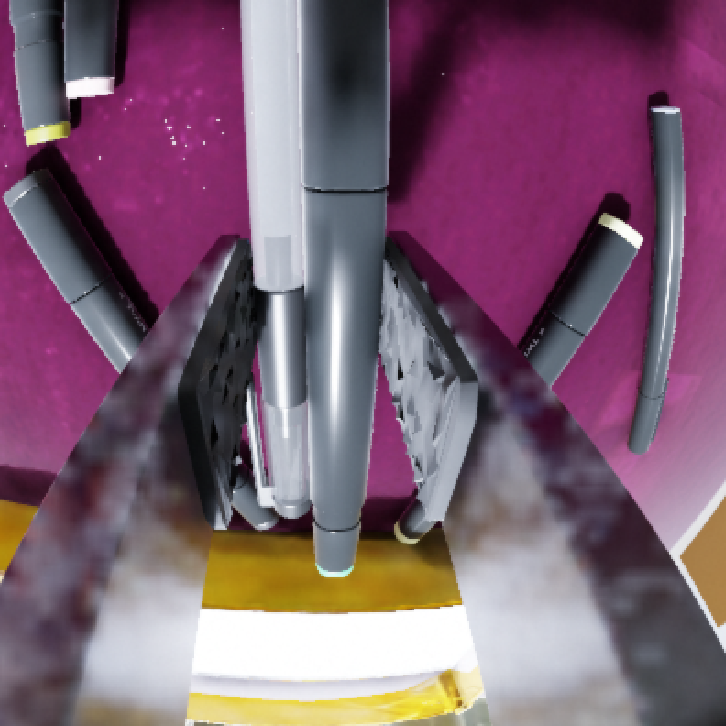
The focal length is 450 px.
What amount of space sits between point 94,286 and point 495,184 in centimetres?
11.6

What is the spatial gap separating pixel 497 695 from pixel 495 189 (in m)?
0.12

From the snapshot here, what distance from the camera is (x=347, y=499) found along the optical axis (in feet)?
0.34

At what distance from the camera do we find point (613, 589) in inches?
0.89

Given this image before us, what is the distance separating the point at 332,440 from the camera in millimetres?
94

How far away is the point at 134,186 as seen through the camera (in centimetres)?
10.4

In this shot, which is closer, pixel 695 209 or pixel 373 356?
pixel 373 356

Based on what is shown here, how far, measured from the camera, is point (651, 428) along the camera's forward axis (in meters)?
0.17

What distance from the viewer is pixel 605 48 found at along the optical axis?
3.83 inches

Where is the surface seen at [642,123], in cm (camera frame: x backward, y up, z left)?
(-11.1, 7.5, -9.3)

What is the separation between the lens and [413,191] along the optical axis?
0.12m

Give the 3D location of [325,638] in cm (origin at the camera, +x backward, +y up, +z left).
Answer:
(-25.8, -18.4, 2.0)

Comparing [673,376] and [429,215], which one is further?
[673,376]

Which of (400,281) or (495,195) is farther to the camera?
(495,195)

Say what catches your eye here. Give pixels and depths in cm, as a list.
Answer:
- black thick marker [110,308]: 10.8 cm
- grey pen [270,0]: 5.2 cm

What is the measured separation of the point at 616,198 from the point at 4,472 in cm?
26.9

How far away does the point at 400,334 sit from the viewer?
6.8 centimetres

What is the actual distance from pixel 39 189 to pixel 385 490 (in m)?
0.16
